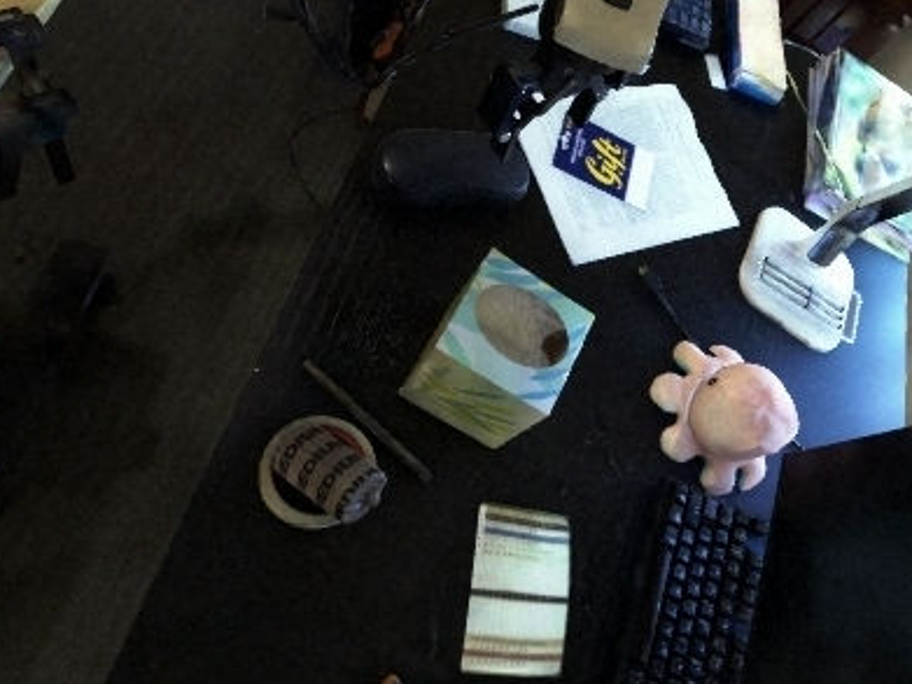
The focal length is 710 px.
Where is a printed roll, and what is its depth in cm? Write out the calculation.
Position in the image: (323, 482)
Opposite edges: (281, 436), (373, 506)
Span in pixels = sqrt((373 - 281)^2 + (506 - 436)^2) = 116 px
True span: about 9.4 cm
Depth = focal length * true span / span in pixels = 710 * 9.4 / 116 = 57.5 cm
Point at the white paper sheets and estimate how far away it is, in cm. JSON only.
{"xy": [588, 225], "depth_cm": 84.1}
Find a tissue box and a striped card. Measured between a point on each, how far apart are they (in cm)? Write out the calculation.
Tissue box: at (458, 379), depth: about 59.7 cm
Striped card: at (504, 643), depth: about 64.2 cm
Difference across the image: about 24.3 cm
Depth difference = 64.2 - 59.7 = 4.5 cm
Straight-line distance = sqrt(difference across the image^2 + depth difference^2) = sqrt(24.3^2 + 4.5^2) = 24.7 cm
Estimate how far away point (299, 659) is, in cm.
56.8
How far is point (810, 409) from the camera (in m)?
0.910
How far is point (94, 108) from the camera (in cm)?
134.6
